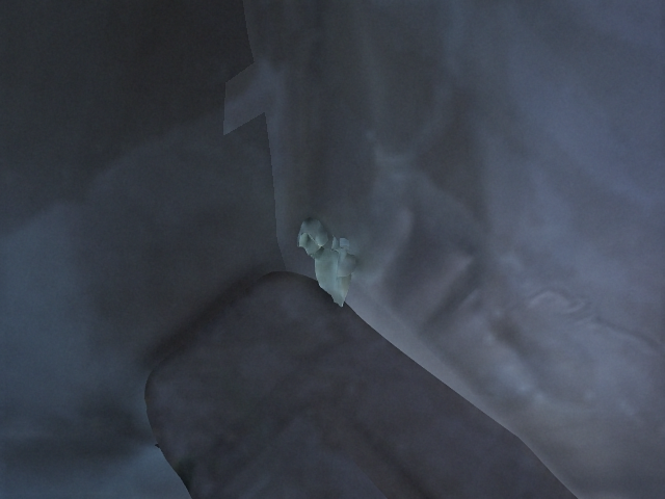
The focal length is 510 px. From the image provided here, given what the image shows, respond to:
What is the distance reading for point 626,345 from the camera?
17.8 centimetres

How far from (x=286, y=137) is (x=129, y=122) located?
91 millimetres

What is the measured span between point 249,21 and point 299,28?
0.021 m

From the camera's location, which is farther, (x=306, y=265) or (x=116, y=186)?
(x=306, y=265)

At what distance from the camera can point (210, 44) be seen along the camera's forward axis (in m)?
0.169

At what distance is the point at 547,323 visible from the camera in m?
0.211

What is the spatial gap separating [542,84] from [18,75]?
12.5 centimetres

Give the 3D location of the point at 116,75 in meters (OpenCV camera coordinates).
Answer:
(-0.063, -0.051, 0.148)

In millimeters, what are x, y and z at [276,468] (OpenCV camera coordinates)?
(-27, 108, 249)

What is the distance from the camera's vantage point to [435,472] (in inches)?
9.38

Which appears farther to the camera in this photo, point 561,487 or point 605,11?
point 561,487

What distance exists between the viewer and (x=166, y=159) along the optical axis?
0.196 m

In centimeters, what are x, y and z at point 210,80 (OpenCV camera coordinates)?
(-4.4, -6.1, 18.3)

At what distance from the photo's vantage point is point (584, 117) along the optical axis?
0.119 m

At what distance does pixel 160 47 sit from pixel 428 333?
207mm

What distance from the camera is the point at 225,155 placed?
0.731ft

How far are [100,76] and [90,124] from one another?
19mm

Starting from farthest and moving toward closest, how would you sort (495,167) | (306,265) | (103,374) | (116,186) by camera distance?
(306,265), (103,374), (116,186), (495,167)

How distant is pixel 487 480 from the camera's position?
229 mm

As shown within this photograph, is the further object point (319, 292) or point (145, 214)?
point (319, 292)

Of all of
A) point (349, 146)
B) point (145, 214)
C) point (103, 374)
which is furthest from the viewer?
point (103, 374)

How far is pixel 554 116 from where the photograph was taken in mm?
126

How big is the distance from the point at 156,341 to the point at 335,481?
13.9cm
